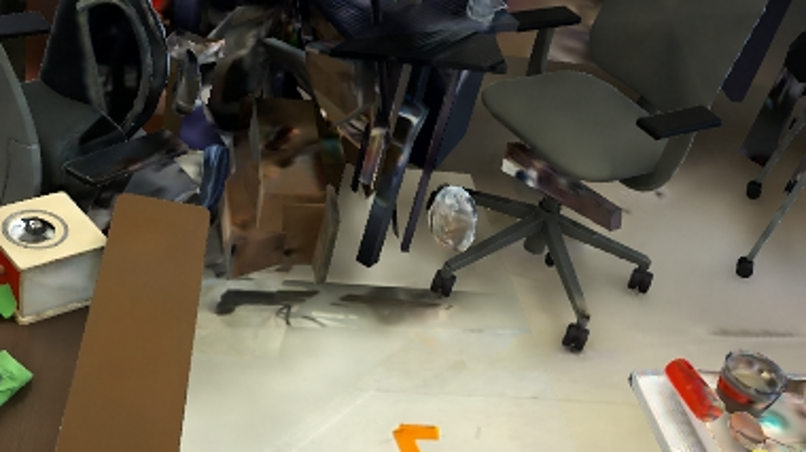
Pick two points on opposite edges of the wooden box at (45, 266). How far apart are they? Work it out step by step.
Real size ≈ 18.4 cm
Edge pixels: (27, 199), (58, 313)
Apparent size = √((58 - 27)² + (313 - 199)²) = 118 px
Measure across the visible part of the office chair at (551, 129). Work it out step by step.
Real size ≈ 51.4 cm
Edge pixels: (483, 104), (672, 175)
Apparent size = √((672 - 483)² + (175 - 104)²) = 202 px
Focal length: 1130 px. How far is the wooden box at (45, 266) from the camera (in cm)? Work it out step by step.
Distance from the camera = focal length × real size / apparent size = 1130 × 18.4 / 118 = 176.2 cm
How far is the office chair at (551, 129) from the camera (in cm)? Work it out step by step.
Distance from the camera = focal length × real size / apparent size = 1130 × 51.4 / 202 = 287.5 cm
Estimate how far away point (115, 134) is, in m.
2.298
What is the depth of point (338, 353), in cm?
287.4
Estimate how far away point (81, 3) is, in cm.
219.2
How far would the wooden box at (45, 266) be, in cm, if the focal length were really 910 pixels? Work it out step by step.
Distance from the camera = focal length × real size / apparent size = 910 × 18.4 / 118 = 141.9 cm
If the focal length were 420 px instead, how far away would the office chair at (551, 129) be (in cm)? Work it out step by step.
Distance from the camera = focal length × real size / apparent size = 420 × 51.4 / 202 = 106.9 cm
